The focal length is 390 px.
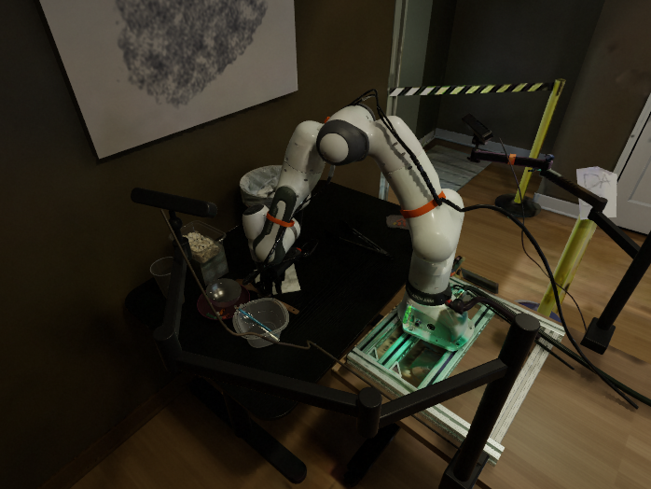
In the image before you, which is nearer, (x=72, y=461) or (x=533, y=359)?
(x=533, y=359)

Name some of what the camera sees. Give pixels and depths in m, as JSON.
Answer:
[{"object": "clear plastic box", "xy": [208, 251], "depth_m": 1.372}, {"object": "bowl", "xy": [226, 298], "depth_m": 1.424}]

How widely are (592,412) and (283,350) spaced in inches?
33.35

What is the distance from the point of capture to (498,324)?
1.262 metres

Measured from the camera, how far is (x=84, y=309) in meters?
1.357

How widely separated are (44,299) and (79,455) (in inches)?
29.98

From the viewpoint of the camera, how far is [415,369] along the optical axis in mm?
1129

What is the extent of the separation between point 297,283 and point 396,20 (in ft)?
5.508

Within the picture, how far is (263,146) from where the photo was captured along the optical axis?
177.3 centimetres

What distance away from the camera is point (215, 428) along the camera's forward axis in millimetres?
1759

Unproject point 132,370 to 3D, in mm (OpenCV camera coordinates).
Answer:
(-815, 530, 1633)

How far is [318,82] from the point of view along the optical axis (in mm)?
1917

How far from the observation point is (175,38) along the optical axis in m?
1.235

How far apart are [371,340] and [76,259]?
990 millimetres

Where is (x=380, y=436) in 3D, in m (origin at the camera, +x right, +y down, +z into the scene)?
(0.219, 0.779, 1.609)

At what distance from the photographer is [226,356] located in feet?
4.034

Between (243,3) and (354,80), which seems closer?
(243,3)
